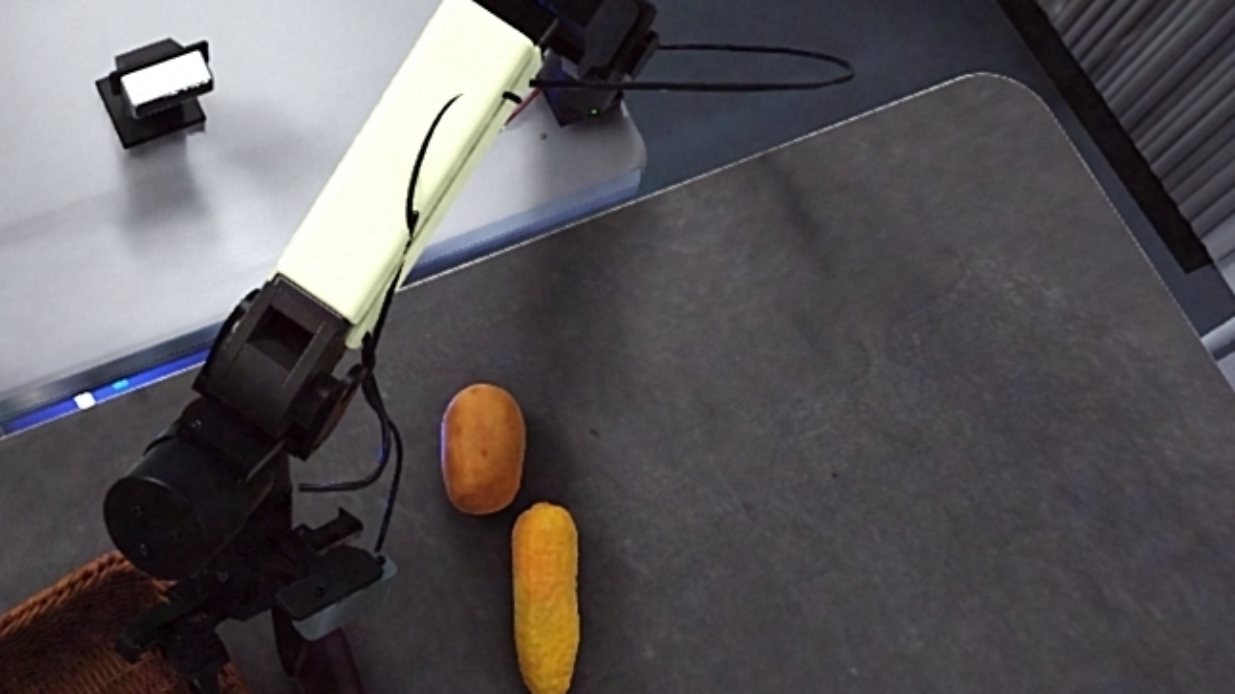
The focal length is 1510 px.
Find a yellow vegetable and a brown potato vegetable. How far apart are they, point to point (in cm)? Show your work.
Yellow vegetable: at (547, 597), depth ~ 100.1 cm
Brown potato vegetable: at (478, 486), depth ~ 100.9 cm
Offset in the image plane ~ 8.6 cm
Depth offset = 100.9 - 100.1 = 0.8 cm
Distance = sqrt(offset in the image plane**2 + depth offset**2) = sqrt(8.6**2 + 0.8**2) = 8.6 cm
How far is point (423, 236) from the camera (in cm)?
75.7
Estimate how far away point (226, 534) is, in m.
0.760
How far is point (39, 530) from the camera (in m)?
1.019
